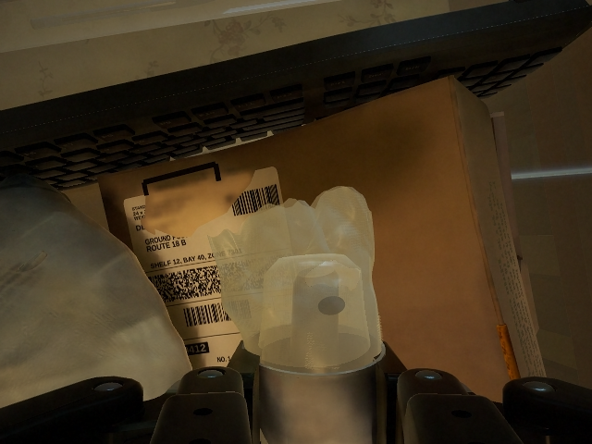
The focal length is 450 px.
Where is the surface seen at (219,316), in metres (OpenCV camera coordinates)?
(-0.046, 0.057, 0.271)

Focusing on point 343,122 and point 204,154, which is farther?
point 204,154

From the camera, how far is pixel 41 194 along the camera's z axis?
0.793 ft

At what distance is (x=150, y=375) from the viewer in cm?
21.7

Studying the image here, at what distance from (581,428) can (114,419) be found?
75mm

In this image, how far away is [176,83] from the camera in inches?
8.45

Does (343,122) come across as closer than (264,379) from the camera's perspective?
No

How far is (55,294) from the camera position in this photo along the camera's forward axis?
0.653ft

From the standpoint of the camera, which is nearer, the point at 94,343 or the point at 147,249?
the point at 94,343

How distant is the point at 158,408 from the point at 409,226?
0.582 ft

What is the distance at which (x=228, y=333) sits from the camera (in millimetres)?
269

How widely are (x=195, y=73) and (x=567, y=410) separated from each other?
200 mm

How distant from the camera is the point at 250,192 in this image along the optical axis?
0.255 meters

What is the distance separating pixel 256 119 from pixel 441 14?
0.113 meters

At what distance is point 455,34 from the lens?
0.213 meters

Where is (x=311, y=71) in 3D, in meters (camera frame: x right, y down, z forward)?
(0.007, -0.071, 0.212)

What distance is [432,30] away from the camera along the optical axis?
0.216 m
